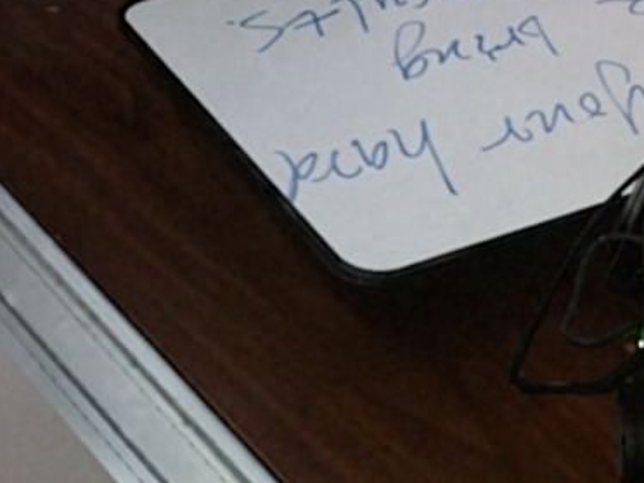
Query: Which one is closer up, the surface at (253,151) or the surface at (637,397)?
1: the surface at (253,151)
2: the surface at (637,397)
Result: 2
Query: distance from camera to the surface at (561,347)?
1: 49.6cm
2: 145.4cm
3: 29.0cm
4: 84.9cm
Result: 4
Query: How far away does the surface at (360,92) sit from the point where this was shot?
1: 90.7cm
2: 62.7cm
Result: 1
Query: The surface at (433,459) — depth?
1: 80.3cm
2: 45.8cm
3: 246.1cm
4: 140.6cm
Result: 1
Query: Work out how far the surface at (579,428) is from the camera's viewpoint.
1: 301.6cm
2: 81.2cm
3: 42.1cm
4: 156.5cm
Result: 2
